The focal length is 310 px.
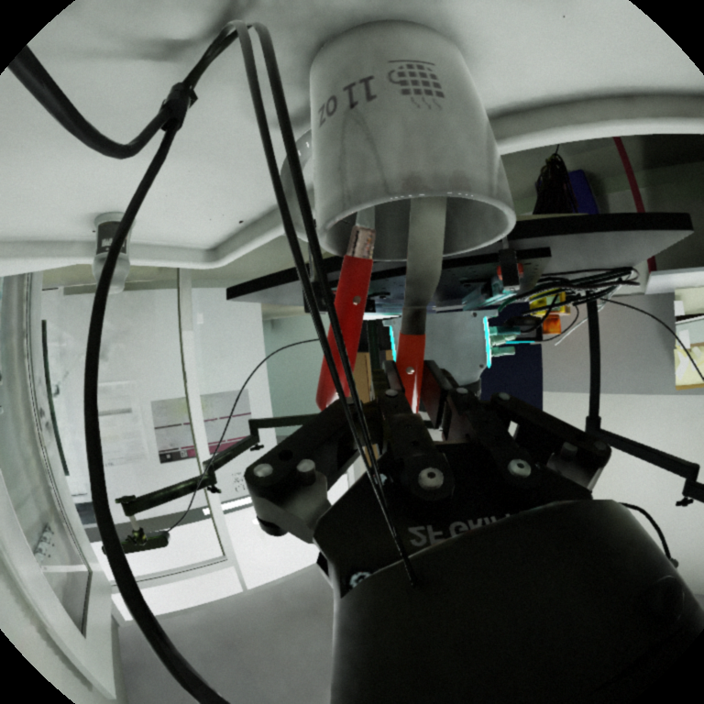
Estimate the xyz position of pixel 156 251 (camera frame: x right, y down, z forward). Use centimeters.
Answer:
(-22.6, -11.6, 29.4)

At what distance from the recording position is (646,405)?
1.18m

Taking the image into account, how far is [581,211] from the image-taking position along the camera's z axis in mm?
1203

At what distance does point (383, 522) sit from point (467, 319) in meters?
0.38

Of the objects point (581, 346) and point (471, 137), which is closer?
point (471, 137)

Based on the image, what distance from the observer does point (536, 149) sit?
3.568ft

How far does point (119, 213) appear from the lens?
0.662 feet

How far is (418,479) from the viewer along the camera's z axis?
71 mm

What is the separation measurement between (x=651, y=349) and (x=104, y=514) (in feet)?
6.71

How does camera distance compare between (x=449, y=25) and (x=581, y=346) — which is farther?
(x=581, y=346)

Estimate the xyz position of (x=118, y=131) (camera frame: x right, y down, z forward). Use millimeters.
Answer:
(-137, -129, 110)

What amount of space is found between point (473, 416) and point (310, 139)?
0.535 ft

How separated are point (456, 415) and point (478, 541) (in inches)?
3.19

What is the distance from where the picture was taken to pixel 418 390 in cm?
16.8

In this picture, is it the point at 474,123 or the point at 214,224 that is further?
the point at 214,224

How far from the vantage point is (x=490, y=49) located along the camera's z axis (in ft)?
0.28

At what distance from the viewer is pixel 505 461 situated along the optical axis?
75 millimetres

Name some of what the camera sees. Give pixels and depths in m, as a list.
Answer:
- knife [417, 289]: 0.143 m
